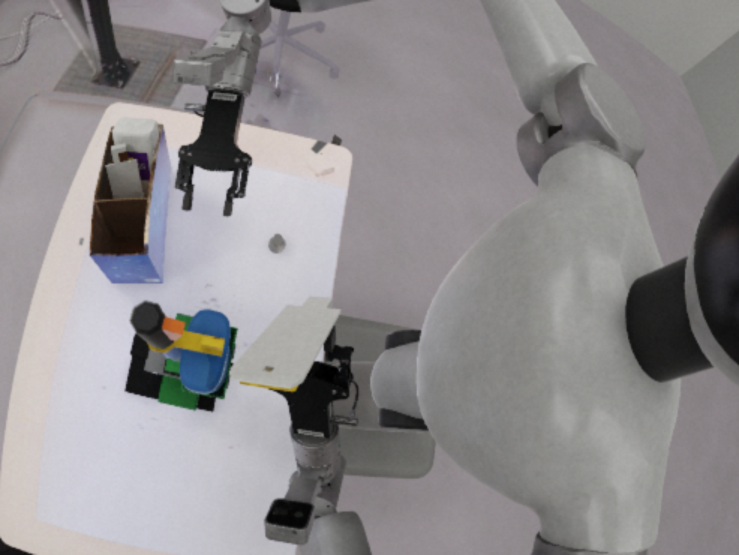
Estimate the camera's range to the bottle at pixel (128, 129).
It's 58.2 cm away.
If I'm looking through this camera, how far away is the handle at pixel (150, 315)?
Close to 30.6 cm.
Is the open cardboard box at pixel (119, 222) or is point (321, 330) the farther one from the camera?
The open cardboard box at pixel (119, 222), I'd say.
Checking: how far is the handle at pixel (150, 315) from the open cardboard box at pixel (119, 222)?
They're about 45.4 cm apart.
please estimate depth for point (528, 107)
41.9 cm from the camera.
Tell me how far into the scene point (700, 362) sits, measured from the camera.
That's 20.3 cm.
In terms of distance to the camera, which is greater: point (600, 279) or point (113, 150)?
Point (113, 150) is further away.
